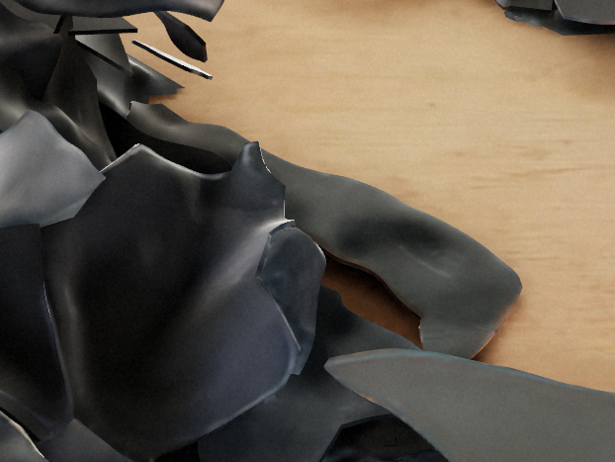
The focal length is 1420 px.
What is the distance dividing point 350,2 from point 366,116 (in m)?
0.063

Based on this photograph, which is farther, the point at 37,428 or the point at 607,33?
the point at 607,33

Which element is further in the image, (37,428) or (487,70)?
(487,70)

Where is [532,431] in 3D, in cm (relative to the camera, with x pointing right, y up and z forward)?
(5.1, -4.6, 32.3)

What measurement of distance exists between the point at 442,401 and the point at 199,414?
6.0 cm

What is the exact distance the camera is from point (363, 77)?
473 millimetres

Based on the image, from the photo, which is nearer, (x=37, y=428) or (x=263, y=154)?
(x=37, y=428)

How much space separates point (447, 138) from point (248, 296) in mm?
136

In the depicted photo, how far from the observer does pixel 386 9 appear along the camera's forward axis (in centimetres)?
50.0

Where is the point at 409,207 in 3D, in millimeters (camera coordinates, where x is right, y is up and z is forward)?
(30, 7, 414)

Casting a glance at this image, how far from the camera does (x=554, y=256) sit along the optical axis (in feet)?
1.352

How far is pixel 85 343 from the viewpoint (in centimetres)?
34.3

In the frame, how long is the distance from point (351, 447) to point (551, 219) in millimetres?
110

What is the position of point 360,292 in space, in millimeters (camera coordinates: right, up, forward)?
(15, -17, 403)

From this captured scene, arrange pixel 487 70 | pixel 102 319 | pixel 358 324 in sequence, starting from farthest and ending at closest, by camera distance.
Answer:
1. pixel 487 70
2. pixel 358 324
3. pixel 102 319

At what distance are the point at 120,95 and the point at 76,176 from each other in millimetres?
122

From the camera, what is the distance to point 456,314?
0.394 meters

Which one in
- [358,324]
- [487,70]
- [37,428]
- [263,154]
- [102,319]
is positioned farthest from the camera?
[487,70]

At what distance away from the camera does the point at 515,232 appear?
419mm

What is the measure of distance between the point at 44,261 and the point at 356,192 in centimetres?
11.4

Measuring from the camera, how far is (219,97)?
1.528 ft

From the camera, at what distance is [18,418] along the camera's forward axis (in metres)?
0.314

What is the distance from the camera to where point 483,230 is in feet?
1.379
